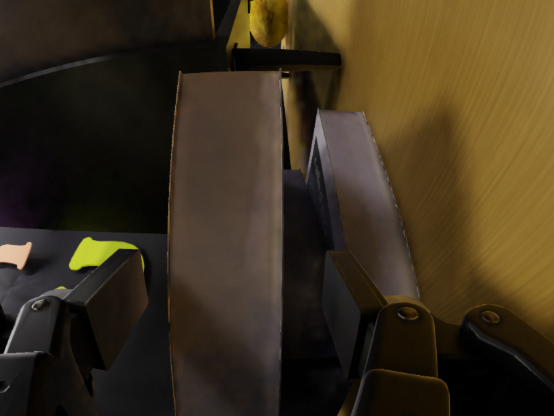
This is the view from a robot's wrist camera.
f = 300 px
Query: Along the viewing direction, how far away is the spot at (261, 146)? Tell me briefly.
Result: Estimated at 10.6 cm.
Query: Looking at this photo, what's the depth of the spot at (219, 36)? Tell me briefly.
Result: It's 26.7 cm away.
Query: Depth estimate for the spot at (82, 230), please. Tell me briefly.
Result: 47.0 cm or so.
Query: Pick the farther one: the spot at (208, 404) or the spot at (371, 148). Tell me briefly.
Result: The spot at (371, 148) sits farther back.
